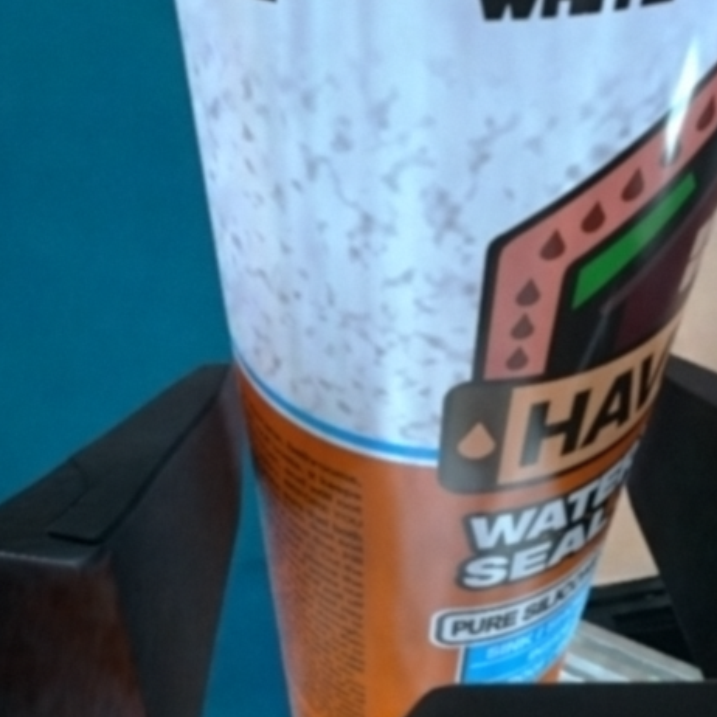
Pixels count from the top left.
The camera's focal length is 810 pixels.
Is the spot at (42, 117) more in the foreground than the spot at (245, 247)? (yes/no)
No.
Is the spot at (491, 298) more in the foreground than the spot at (96, 253)? (yes/no)
Yes.
I'm wondering how far the spot at (491, 298) is from the spot at (543, 475). Use a full sentence.
The spot at (491, 298) lies at a distance from the spot at (543, 475) of about 2.3 cm.
Camera-to-spot at (705, 166) range? Use a full sentence.
The camera sees the spot at (705, 166) at a depth of 6.2 cm.
Guess how far the spot at (303, 283) is from the lens. Use a full sentence.
From the look of it, the spot at (303, 283) is 6.6 cm from the camera.
From where this photo was taken, how far away is the spot at (543, 475)? Use a full sentence.
In this image, the depth of the spot at (543, 475) is roughly 7.8 cm.
